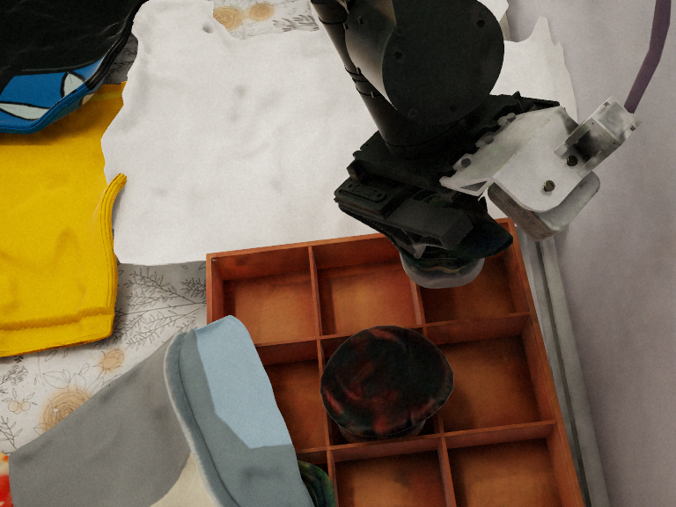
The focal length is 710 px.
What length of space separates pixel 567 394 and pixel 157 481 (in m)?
0.348

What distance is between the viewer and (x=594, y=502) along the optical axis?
0.561 m

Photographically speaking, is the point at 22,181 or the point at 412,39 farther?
the point at 22,181

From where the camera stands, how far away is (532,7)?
702 mm

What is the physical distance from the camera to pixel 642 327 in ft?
1.548

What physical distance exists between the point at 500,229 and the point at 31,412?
0.411 m

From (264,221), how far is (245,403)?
18.9 cm

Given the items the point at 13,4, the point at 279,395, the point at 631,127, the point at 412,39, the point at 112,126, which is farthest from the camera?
the point at 13,4

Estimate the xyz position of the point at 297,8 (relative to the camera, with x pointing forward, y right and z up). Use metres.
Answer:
(0.786, -0.046, 0.273)

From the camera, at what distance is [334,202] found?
25.34 inches

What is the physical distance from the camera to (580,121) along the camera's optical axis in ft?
1.884

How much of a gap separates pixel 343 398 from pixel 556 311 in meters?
0.237

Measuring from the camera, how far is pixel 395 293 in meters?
0.613

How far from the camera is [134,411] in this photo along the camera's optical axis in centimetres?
56.2

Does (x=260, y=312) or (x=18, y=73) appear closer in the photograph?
(x=260, y=312)

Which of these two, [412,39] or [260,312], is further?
[260,312]

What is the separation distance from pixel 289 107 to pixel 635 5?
0.347m

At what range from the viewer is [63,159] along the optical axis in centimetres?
68.8

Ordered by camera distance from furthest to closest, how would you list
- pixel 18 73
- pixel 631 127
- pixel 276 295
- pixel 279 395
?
pixel 18 73 > pixel 276 295 > pixel 279 395 > pixel 631 127

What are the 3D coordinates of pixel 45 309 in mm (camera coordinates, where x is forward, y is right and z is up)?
(620, -257, -49)

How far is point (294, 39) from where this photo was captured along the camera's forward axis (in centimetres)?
74.6

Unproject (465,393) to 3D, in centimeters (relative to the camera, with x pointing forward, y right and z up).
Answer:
(56.8, 10.2, -11.3)

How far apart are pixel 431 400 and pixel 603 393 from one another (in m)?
0.160
